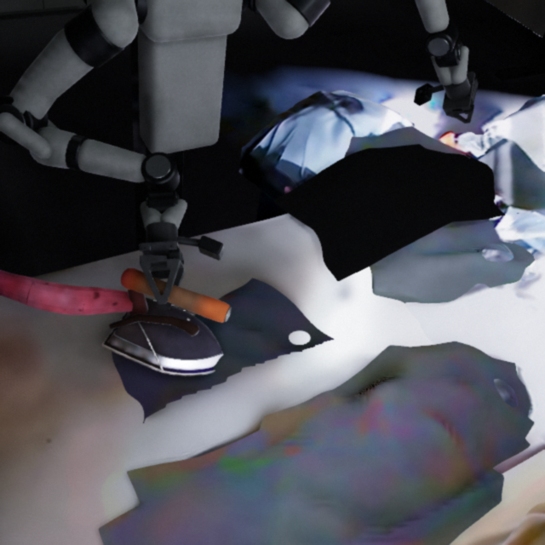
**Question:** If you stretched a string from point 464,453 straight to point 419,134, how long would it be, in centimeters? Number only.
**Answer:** 99.7

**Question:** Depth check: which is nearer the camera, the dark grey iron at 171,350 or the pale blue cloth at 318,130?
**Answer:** dark grey iron

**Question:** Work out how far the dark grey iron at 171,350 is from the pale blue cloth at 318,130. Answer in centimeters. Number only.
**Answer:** 83.0

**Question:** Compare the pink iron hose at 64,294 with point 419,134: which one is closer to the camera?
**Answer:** pink iron hose at 64,294

